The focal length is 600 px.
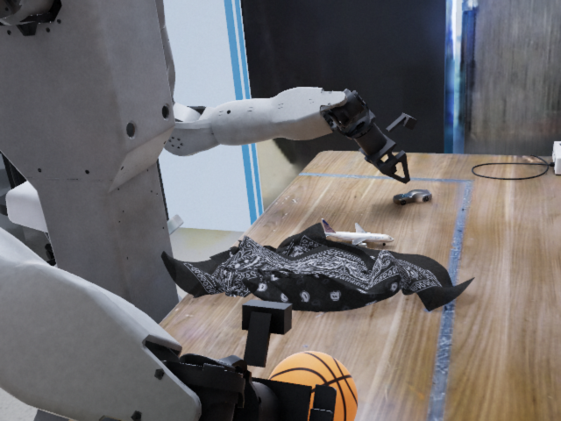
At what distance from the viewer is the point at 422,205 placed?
1404mm

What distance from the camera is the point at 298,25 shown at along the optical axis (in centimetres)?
286.4

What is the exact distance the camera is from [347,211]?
141.1 centimetres

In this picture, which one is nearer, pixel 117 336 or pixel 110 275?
pixel 117 336

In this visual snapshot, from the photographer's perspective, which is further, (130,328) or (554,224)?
(554,224)

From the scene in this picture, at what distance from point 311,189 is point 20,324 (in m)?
1.18

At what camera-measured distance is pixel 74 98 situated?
3.288 ft

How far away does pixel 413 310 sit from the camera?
1.01m

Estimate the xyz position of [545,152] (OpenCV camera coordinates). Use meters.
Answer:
(1.225, -0.269, 2.771)

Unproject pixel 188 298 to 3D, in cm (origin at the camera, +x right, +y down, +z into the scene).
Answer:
(-17.1, 16.3, 110.8)

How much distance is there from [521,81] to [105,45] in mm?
2234

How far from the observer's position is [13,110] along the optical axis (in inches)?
41.56

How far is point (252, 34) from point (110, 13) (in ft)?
6.83

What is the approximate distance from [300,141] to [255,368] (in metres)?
2.28

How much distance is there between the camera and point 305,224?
1364 millimetres

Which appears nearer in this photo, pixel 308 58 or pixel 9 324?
pixel 9 324

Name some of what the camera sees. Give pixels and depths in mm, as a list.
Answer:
- toy plane (373, 237): 1225 mm

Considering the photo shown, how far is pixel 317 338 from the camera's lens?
37.61 inches
